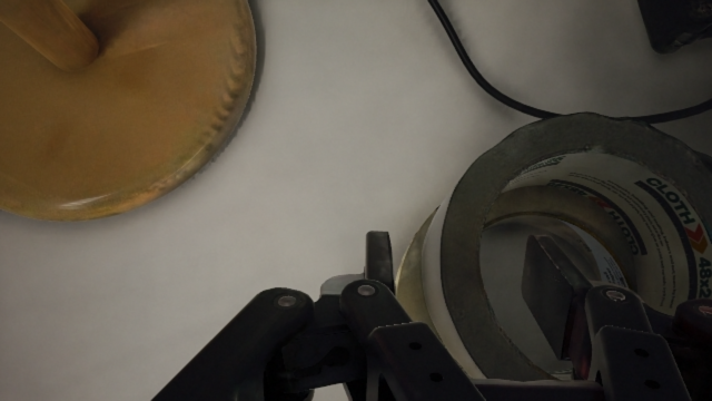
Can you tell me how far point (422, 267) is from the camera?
21.7 cm

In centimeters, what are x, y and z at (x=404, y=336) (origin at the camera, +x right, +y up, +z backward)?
(0.9, -2.6, -9.9)

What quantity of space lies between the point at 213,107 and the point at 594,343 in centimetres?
19.2

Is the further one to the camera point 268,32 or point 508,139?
point 268,32

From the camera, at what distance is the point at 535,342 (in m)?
0.24

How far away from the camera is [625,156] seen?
0.582 ft

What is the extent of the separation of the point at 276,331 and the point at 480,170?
0.10 m

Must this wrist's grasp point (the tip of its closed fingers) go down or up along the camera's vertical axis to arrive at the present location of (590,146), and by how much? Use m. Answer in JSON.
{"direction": "up", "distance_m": 0.037}

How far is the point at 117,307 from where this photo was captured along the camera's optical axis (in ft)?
0.79

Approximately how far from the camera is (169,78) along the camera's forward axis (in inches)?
9.75

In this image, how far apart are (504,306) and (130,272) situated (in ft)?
0.56

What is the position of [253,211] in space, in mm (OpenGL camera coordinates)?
(-48, -5, -249)

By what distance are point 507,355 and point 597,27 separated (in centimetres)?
18.6

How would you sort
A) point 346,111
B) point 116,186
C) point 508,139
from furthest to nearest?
point 346,111
point 116,186
point 508,139

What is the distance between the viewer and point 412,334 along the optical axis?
100mm

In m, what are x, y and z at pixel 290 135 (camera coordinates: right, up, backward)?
(-0.031, 0.031, -0.256)

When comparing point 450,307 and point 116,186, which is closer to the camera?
point 450,307

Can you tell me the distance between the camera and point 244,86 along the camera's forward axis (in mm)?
251

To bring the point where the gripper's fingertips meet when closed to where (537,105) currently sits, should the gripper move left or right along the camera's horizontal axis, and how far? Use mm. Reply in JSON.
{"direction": "right", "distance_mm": 57}

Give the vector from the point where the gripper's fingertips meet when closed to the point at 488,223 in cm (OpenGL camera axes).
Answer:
(2.4, 0.9, -5.0)

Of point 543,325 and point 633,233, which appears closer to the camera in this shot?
point 543,325

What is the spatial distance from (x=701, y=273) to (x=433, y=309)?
9.1 centimetres

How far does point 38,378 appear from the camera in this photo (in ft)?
0.77

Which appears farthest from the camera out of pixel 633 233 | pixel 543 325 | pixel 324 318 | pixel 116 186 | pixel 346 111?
pixel 346 111

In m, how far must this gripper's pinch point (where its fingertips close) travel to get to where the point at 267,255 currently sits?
0.10

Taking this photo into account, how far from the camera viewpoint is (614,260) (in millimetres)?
220

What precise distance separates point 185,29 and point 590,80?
0.651 ft
